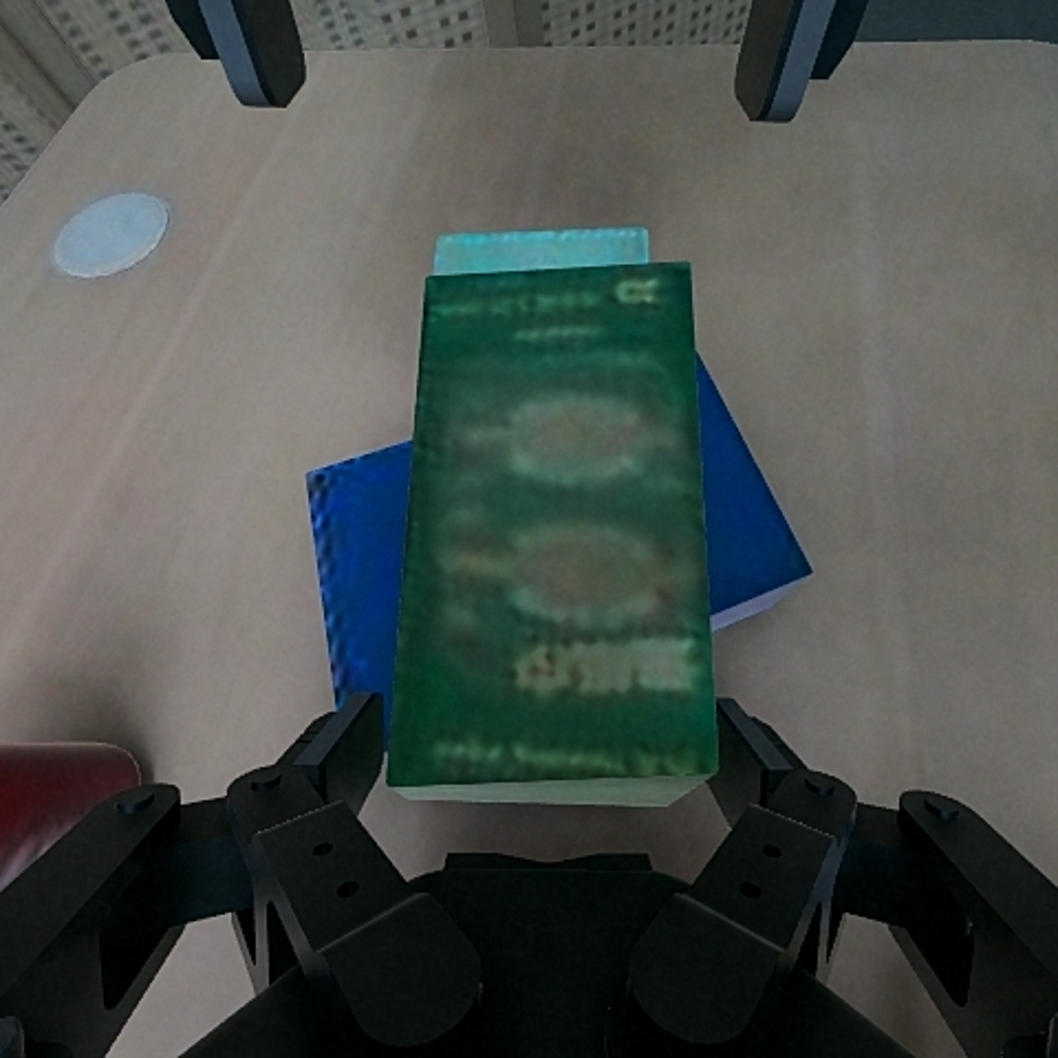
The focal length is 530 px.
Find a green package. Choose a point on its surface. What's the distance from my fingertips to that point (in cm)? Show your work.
Where the fingertips would meet: pixel (543, 721), depth ≈ 14.7 cm
Green package: pixel (519, 629), depth ≈ 12.9 cm
Forward = object depth − fingertip depth = 12.9 − 14.7 = -1.8 cm
Right of the fingertips ≈ -0.6 cm
Down from the fingertips ≈ -2.8 cm
Total distance = √(forward² + right² + down²) = √((-1.8)² + (-0.6)² + (-2.8)²) = 3.4 cm
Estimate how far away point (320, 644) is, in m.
0.22
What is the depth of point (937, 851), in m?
0.08
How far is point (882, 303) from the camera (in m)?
0.26
